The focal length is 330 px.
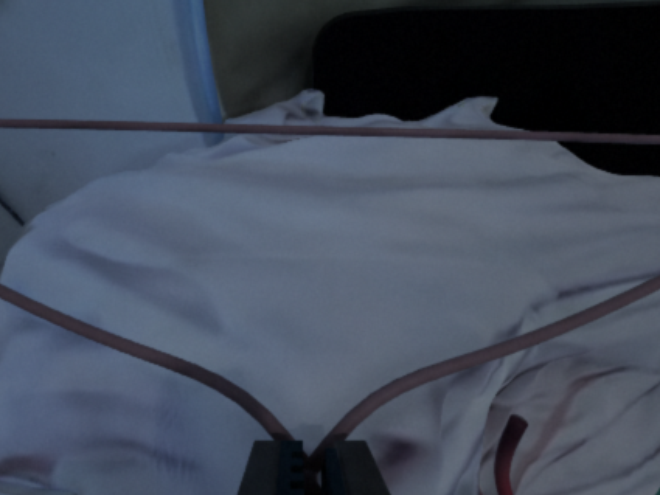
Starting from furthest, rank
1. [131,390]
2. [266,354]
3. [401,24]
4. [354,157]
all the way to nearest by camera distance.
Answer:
1. [401,24]
2. [354,157]
3. [131,390]
4. [266,354]

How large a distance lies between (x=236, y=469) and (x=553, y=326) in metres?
0.09

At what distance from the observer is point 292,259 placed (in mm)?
140

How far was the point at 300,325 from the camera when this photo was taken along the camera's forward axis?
10.9 centimetres

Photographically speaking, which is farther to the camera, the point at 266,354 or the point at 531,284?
the point at 531,284

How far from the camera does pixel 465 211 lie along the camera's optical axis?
17.2cm

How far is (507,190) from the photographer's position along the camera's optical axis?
19.4cm

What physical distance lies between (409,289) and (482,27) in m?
0.29

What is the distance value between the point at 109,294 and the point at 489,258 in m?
0.17

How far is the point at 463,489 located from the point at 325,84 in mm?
319

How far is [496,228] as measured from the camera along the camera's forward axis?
16.6 cm

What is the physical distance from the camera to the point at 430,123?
31.6cm

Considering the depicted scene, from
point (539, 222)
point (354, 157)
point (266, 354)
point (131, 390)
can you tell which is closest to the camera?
point (266, 354)

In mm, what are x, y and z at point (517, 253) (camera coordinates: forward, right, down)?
(154, 79, 5)

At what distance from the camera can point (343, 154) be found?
23.7 cm

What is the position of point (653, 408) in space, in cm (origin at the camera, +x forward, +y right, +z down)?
(17.2, 15.6, 8.1)

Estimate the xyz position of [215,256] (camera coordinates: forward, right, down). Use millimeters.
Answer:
(141, -51, 5)

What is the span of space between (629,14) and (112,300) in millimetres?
445

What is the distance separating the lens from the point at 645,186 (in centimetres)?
20.7

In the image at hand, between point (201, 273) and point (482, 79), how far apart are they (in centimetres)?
32.6

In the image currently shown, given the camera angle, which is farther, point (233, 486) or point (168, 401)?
point (168, 401)

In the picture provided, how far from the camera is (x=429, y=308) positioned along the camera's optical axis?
0.389 ft

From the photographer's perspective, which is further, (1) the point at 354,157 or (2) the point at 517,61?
(2) the point at 517,61
